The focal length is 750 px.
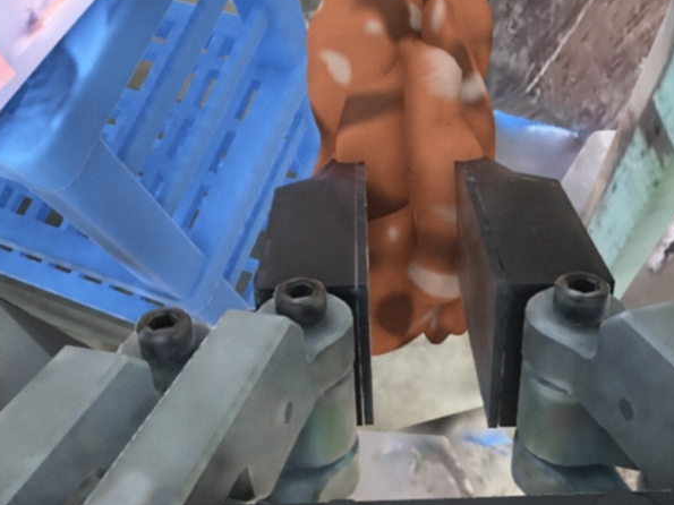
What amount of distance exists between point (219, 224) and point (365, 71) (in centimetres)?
25.7

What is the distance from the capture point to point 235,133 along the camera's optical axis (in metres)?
0.385

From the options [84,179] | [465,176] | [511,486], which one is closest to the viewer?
[465,176]

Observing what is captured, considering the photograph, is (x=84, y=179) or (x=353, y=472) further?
(x=84, y=179)

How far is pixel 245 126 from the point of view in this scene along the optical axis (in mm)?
384

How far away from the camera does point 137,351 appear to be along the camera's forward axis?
0.070 meters

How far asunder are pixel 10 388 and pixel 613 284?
0.601 m

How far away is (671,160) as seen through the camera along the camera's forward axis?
37.1 centimetres

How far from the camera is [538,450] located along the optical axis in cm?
7.7

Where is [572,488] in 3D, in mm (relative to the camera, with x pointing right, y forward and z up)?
(24, 75, -24)

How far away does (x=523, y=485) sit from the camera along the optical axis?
8.1 cm

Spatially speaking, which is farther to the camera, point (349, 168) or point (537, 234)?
point (349, 168)

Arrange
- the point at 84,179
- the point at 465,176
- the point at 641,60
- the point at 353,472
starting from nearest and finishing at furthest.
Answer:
the point at 353,472 < the point at 465,176 < the point at 84,179 < the point at 641,60

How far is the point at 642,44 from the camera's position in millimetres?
634

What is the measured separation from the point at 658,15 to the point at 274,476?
649 millimetres

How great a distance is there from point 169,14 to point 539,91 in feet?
1.464

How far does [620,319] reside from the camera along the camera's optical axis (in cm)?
6.0

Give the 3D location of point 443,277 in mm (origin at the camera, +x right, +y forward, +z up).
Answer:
(17, 121, -4)

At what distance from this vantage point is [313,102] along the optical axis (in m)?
0.124

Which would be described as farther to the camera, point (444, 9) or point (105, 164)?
point (105, 164)

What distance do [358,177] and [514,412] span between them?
0.039 metres

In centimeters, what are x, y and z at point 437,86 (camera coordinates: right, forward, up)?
(1.6, 11.5, 2.6)

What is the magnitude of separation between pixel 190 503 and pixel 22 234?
1.201 ft
